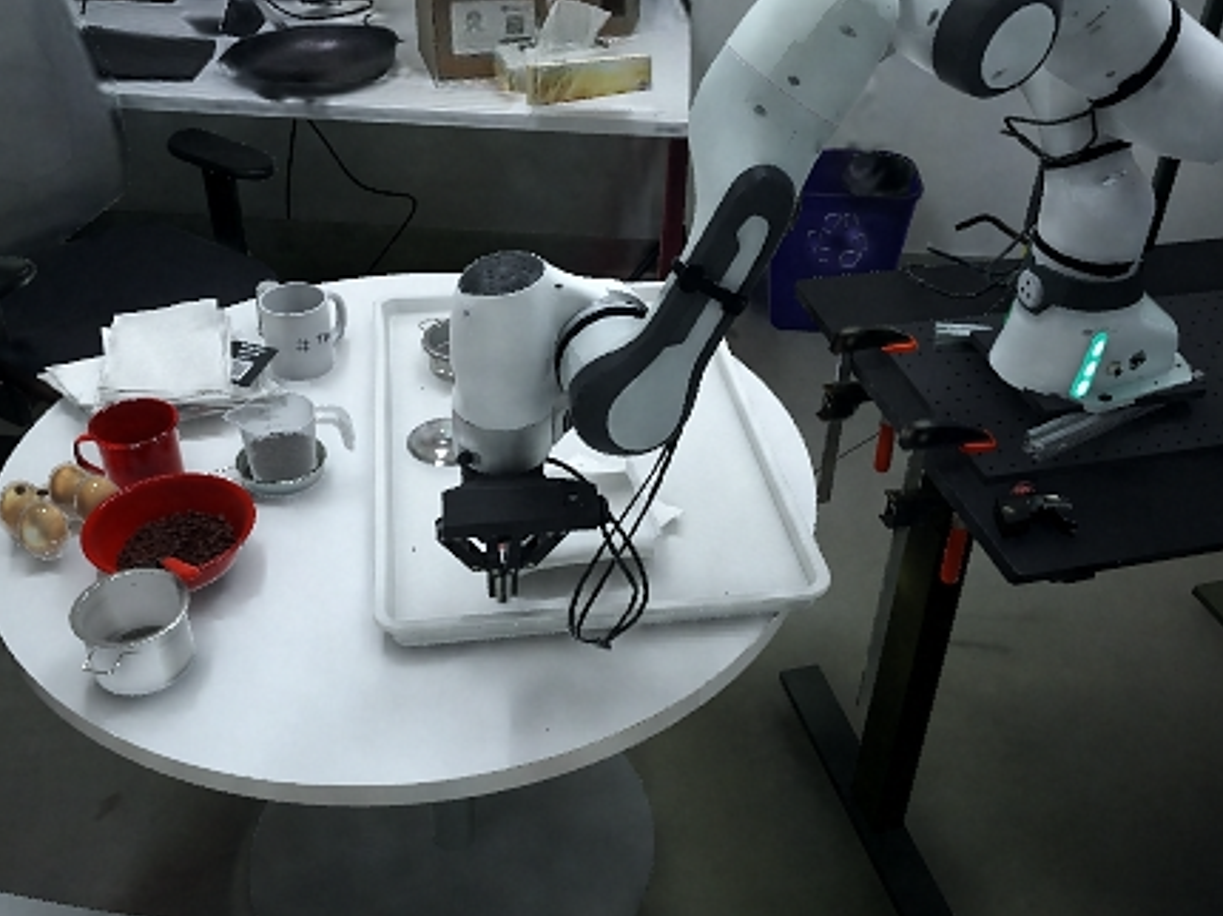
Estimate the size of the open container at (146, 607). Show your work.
Actual size: about 11.6 cm
Edges: (125, 569), (138, 693)
Size in the image = sqrt((138 - 125)^2 + (693 - 569)^2) = 125 px
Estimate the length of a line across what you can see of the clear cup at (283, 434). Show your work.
Actual size: about 10.6 cm
Edges: (248, 452), (338, 406)
Size in the image = sqrt((338 - 248)^2 + (452 - 406)^2) = 101 px
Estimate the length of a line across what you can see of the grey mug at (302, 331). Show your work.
Actual size: about 12.6 cm
Edges: (302, 281), (302, 381)
Size in the image = 381 - 281 = 100 px
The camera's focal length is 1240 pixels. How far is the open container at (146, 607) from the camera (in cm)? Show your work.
Depth = focal length * actual size / size in the image = 1240 * 11.6 / 125 = 115.1 cm
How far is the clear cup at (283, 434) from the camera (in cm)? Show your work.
Depth = focal length * actual size / size in the image = 1240 * 10.6 / 101 = 130.1 cm
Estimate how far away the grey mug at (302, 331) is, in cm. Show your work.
Depth = focal length * actual size / size in the image = 1240 * 12.6 / 100 = 156.2 cm
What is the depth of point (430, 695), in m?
1.14
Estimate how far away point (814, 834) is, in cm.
189.0
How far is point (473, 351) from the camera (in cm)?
100.8
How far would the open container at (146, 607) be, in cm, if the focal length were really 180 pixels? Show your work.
Depth = focal length * actual size / size in the image = 180 * 11.6 / 125 = 16.7 cm
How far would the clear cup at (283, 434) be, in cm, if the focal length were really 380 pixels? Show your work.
Depth = focal length * actual size / size in the image = 380 * 10.6 / 101 = 39.9 cm
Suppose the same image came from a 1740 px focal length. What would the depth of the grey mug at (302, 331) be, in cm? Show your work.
Depth = focal length * actual size / size in the image = 1740 * 12.6 / 100 = 219.2 cm
